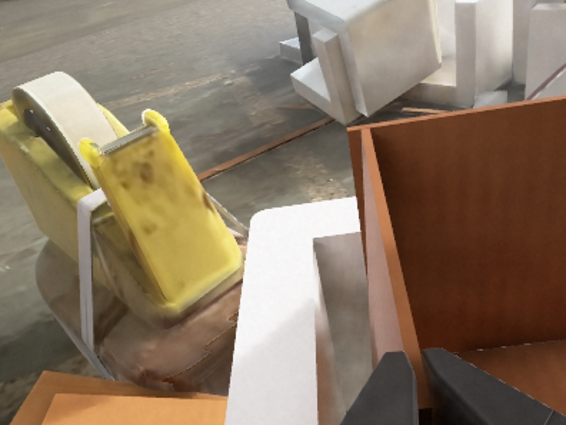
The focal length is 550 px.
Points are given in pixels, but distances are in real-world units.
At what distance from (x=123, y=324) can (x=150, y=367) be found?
4.7 centimetres

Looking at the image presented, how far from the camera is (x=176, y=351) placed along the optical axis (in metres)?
0.36

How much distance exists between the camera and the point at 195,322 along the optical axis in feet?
1.23

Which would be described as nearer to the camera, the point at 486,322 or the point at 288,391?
the point at 288,391

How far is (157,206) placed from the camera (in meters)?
0.35

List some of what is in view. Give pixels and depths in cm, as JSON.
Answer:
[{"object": "yellow tape dispenser", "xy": [143, 259], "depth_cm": 35.4}]

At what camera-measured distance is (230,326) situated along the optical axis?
37.9 cm

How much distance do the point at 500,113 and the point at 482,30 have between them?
0.68 m

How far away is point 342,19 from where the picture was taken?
2.431 ft

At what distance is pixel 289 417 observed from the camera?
0.17 meters

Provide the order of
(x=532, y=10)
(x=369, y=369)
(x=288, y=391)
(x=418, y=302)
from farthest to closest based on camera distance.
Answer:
(x=532, y=10) > (x=369, y=369) > (x=418, y=302) > (x=288, y=391)

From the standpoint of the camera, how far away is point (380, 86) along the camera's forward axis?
0.83 metres

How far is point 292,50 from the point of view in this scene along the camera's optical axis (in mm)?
1217

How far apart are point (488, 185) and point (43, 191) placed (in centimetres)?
33.9

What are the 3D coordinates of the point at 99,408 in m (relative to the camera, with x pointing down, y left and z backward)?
(0.122, 0.113, -0.344)

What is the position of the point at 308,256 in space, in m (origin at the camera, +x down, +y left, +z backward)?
(0.019, -0.011, -0.232)

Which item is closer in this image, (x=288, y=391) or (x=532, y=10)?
(x=288, y=391)
